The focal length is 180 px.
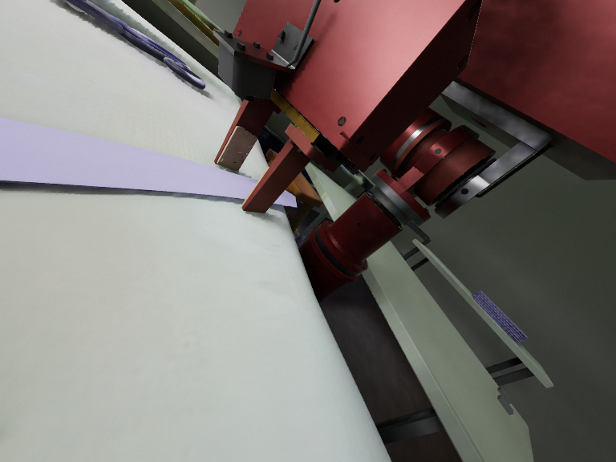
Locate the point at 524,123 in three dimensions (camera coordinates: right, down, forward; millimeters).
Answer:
(238, -119, 203)

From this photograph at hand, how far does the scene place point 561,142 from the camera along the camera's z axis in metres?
0.193

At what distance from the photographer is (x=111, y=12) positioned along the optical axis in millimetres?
267

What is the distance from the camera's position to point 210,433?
5.7cm

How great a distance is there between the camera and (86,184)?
80 mm

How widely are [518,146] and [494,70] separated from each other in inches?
3.44

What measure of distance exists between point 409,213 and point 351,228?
0.312 feet

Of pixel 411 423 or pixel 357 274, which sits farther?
pixel 411 423

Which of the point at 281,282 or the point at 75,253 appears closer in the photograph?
the point at 75,253

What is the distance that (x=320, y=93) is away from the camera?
9.9cm

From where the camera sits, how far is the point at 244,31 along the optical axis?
13.4 cm

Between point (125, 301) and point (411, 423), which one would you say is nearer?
point (125, 301)

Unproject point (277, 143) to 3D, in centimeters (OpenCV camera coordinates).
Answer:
(-19.5, -56.8, 119.6)

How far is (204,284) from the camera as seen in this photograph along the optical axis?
3.44 inches

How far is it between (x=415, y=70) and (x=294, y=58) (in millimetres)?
63

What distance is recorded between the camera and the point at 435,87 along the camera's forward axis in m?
0.098

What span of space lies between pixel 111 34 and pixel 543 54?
455 mm
